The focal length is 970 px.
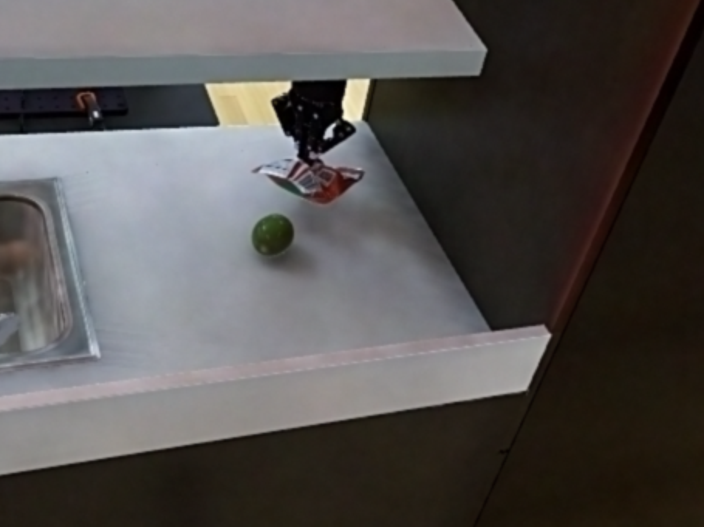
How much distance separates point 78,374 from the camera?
3.745ft

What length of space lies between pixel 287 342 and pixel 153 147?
0.445m

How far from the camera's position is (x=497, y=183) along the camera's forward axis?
4.190ft

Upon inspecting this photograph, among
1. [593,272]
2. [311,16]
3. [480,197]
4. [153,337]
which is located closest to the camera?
[311,16]

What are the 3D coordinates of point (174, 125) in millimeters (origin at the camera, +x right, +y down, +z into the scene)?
(-296, -229, 1617)

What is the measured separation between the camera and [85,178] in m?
1.419

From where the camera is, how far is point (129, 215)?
1.374 meters

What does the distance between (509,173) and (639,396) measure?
0.382m

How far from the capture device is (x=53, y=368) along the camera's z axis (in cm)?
114.2

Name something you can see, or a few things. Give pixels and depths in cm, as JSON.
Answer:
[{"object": "faucet handle", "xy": [6, 325], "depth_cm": 105.5}, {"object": "green lime", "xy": [266, 240], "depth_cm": 132.5}]

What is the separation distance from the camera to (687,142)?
1029 mm

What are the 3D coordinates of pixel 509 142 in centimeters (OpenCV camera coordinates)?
(20.1, -15.4, 124.0)

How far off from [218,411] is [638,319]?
54.1 cm

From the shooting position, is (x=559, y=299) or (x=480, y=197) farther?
(x=480, y=197)

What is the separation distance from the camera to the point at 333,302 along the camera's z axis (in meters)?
1.314

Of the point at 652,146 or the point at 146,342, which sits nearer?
the point at 652,146

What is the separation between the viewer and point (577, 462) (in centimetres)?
143.5

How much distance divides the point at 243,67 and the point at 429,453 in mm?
671
